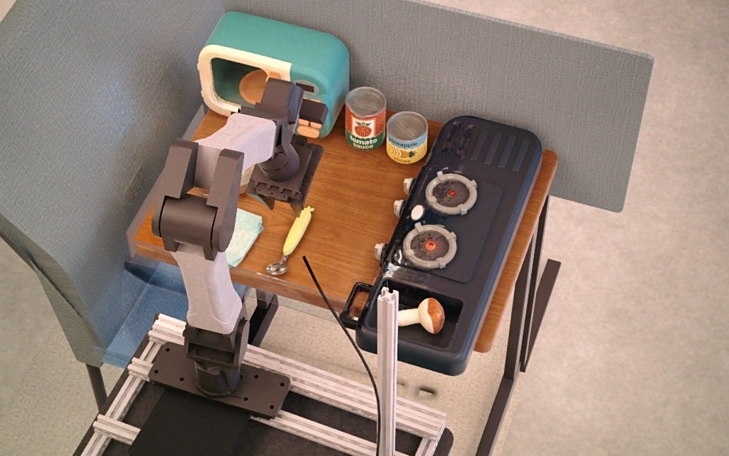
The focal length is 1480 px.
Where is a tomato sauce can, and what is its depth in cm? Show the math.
Position in the image: (371, 117)
Opposite edges: (365, 86), (365, 150)
Size in pixels = 150 - 86 = 64 px
Physical size: about 10.5 cm
Depth = focal length * physical size / size in pixels = 1480 * 10.5 / 64 = 242.8 cm
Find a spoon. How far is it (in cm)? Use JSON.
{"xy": [290, 244], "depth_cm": 230.7}
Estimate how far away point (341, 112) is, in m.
2.500
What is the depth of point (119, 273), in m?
2.444
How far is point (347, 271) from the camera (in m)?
2.292
